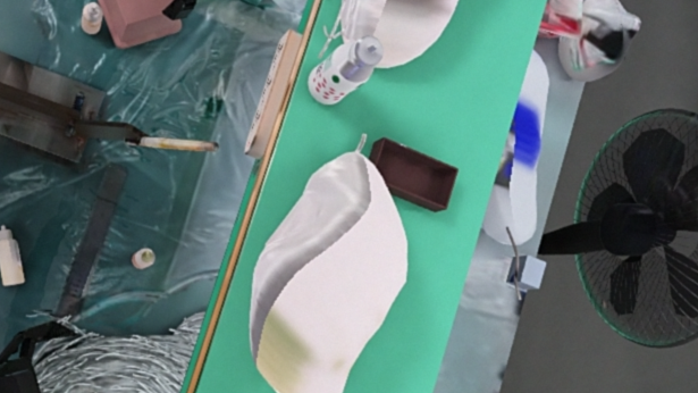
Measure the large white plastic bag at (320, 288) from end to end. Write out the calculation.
Real span: about 29.9 cm
Opposite edges: (267, 381), (383, 179)
Apparent span = sqrt((383 - 267)^2 + (381 - 179)^2) = 233 px
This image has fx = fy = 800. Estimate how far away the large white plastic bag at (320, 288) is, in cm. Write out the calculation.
Distance from the camera = focal length * real span / apparent span = 800 * 29.9 / 233 = 102.7 cm
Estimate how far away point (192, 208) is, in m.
1.57
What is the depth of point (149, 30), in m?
1.52
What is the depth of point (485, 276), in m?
1.76
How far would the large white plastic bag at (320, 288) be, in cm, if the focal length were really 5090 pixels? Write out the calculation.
Distance from the camera = focal length * real span / apparent span = 5090 * 29.9 / 233 = 653.2 cm
